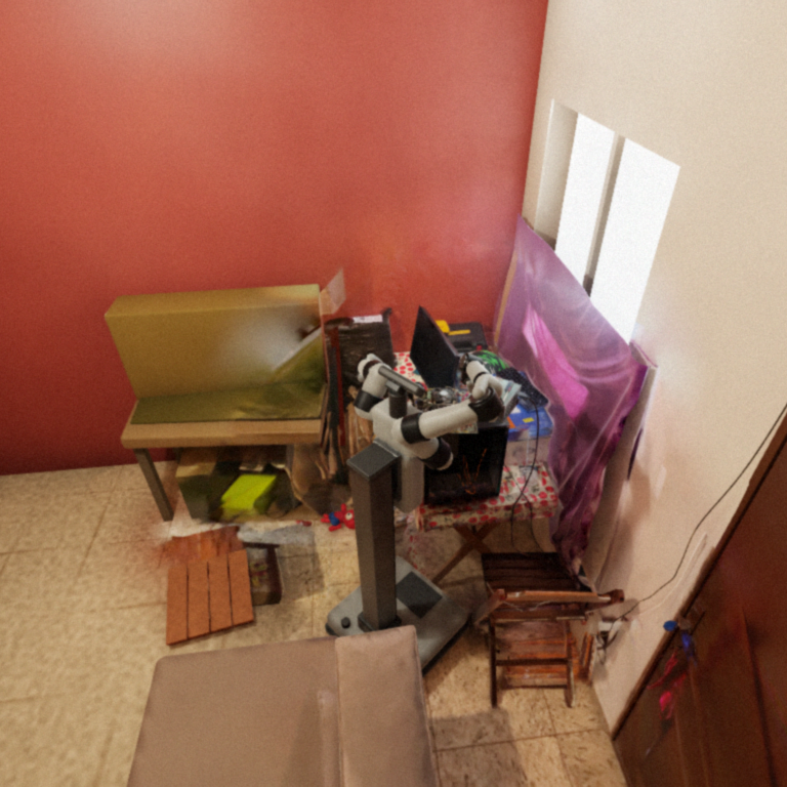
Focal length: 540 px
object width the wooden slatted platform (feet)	1.3
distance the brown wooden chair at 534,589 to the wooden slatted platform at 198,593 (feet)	5.3
